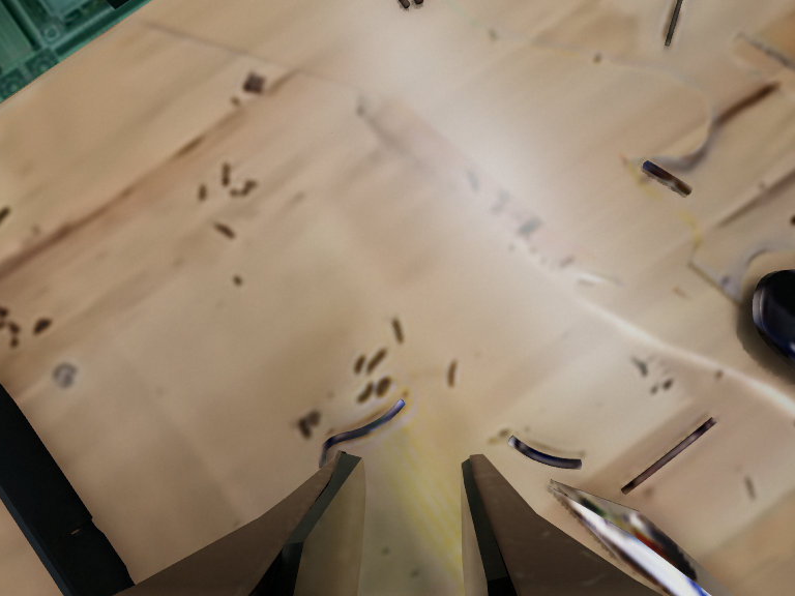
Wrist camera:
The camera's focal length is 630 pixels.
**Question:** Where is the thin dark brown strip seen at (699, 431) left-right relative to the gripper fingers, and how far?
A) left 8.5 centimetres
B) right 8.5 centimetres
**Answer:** B) right 8.5 centimetres

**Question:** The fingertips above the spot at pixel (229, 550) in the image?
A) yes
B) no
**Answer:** A) yes

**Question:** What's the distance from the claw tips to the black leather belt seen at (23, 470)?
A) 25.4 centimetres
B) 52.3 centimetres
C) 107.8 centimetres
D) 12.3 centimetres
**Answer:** D) 12.3 centimetres

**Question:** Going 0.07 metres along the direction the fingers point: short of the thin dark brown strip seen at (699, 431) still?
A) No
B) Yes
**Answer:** A) No

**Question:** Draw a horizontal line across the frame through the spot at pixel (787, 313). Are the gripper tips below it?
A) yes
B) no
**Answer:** A) yes

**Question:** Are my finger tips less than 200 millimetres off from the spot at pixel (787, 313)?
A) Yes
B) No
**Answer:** A) Yes

